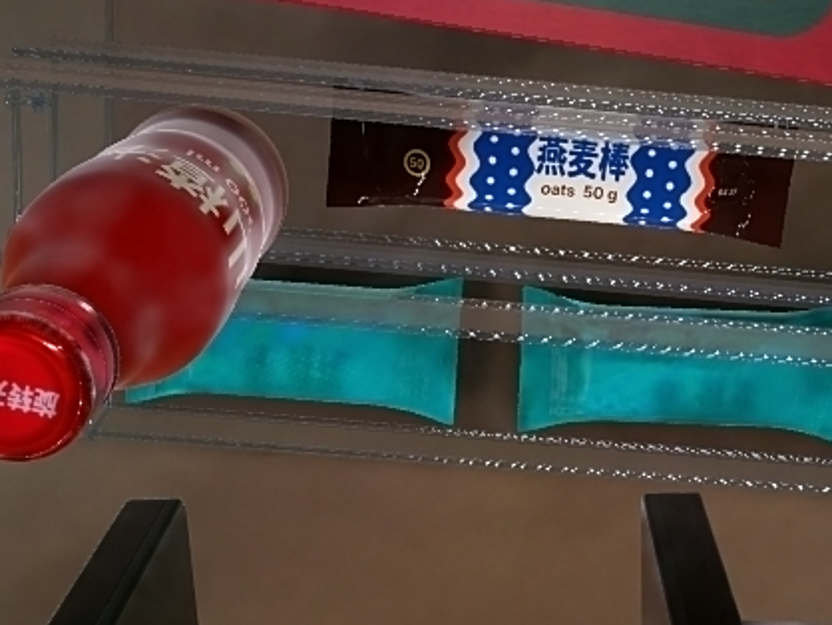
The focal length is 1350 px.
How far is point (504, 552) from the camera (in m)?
0.540
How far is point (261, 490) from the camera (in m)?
0.531
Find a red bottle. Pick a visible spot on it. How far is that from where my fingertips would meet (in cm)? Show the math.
Where the fingertips would meet: at (419, 563), depth ≈ 16.9 cm
Red bottle: at (190, 170), depth ≈ 32.5 cm
Ahead = object depth − fingertip depth = 32.5 − 16.9 = 15.6 cm
Right of the fingertips ≈ -6.4 cm
Down from the fingertips ≈ -6.7 cm
Distance = √(ahead² + right² + down²) = √(15.6² + (-6.4)² + (-6.7)²) = 18.1 cm
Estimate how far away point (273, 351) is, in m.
0.489
